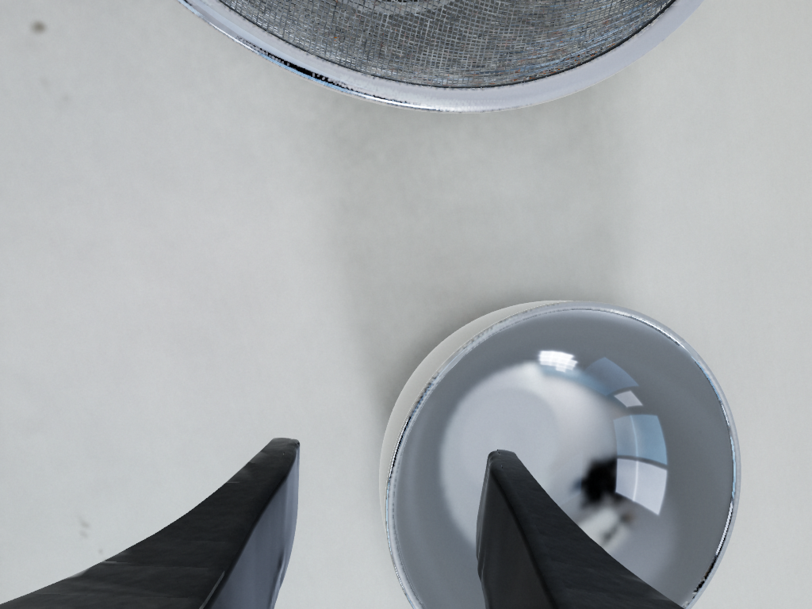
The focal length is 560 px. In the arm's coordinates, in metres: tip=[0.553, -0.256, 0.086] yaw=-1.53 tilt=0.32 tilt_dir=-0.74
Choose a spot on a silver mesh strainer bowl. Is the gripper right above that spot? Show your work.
Silver mesh strainer bowl: pixel (296, 59)
Going straight down, the gripper lands at: (334, 371)
Gap right in the image ≈ -0.026 m
Gap up in the image ≈ 0.094 m
Image right, in the arm's axes = (cos(yaw), sin(yaw)) = (cos(-1.53), sin(-1.53)) = (0.041, -0.999)
Image up, in the arm's axes = (-sin(yaw), cos(yaw)) = (0.999, 0.041)
Move = gap right × image right + gap up × image up = -0.026 × (0.041, -0.999) + 0.094 × (0.999, 0.041) = (0.093, 0.030) m
New position = tip + move = (0.553, -0.256) + (0.093, 0.030) = (0.646, -0.226) m
Length of the move = √(0.093² + 0.030²) = 0.098 m
Lined up (within 0.02 m)? 0.098 ≥ 0.02, so no
